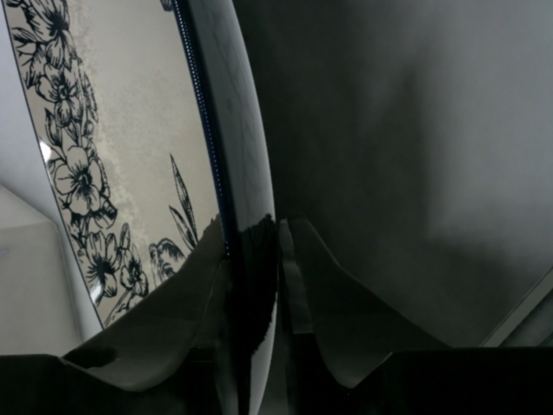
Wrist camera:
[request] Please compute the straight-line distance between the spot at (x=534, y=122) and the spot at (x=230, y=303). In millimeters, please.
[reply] 60 mm.
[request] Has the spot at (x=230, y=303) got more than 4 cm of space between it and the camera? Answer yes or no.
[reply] Yes.
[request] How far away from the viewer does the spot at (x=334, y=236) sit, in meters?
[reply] 0.170 m.
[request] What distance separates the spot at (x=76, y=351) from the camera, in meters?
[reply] 0.078 m.
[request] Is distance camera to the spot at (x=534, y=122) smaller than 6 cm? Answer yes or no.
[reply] No.
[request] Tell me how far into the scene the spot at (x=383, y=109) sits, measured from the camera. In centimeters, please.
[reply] 14.3 cm.
